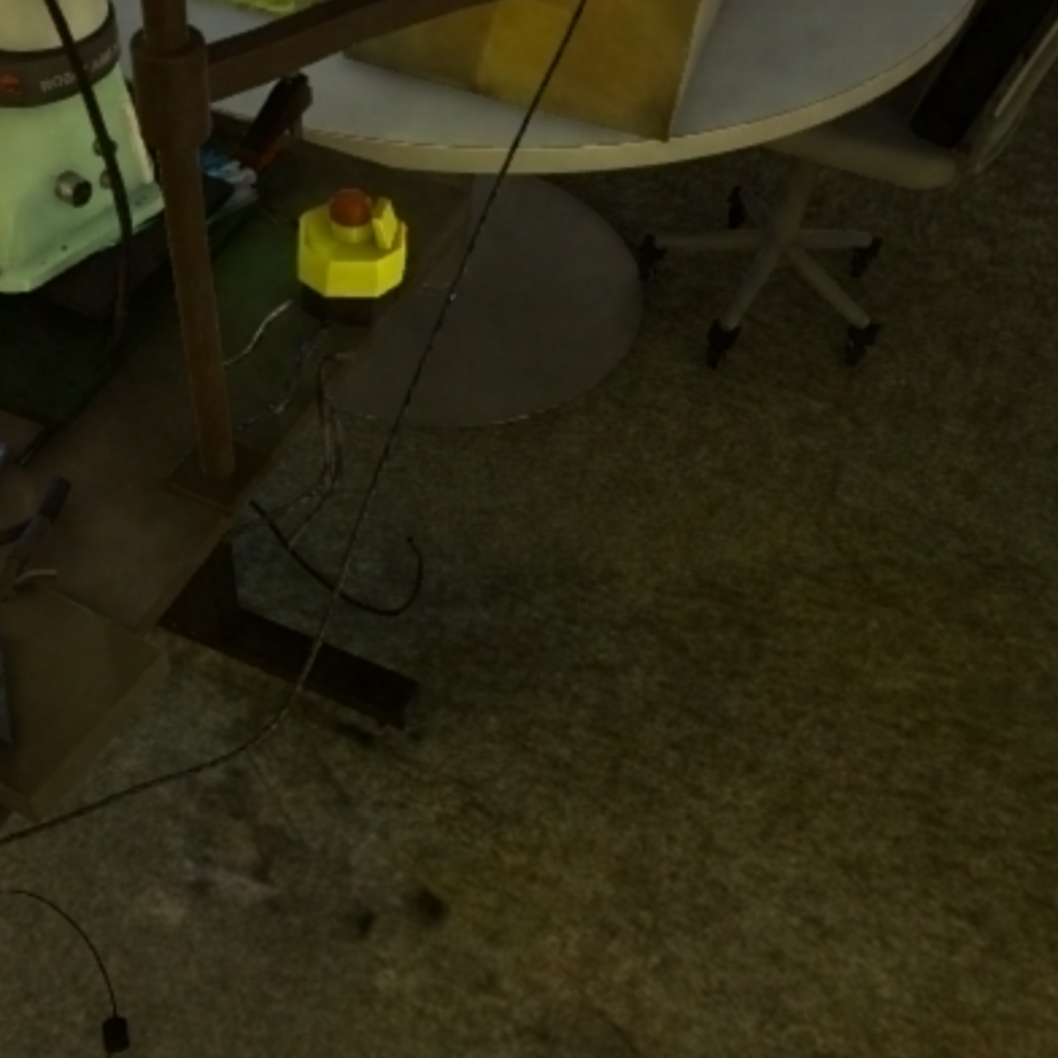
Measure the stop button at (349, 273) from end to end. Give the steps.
Real span ≈ 10.6 cm
Opposite edges: (346, 326), (355, 189)
Apparent span = √((355 − 346)² + (326 − 189)²) = 137 px
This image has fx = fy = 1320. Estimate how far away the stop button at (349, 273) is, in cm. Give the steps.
Distance from the camera = focal length × real span ÷ apparent span = 1320 × 10.6 ÷ 137 = 102.1 cm
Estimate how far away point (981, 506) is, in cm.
201.9
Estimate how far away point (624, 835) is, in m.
1.646
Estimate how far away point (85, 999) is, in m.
1.488
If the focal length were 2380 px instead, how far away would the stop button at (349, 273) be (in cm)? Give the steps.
Distance from the camera = focal length × real span ÷ apparent span = 2380 × 10.6 ÷ 137 = 184.1 cm
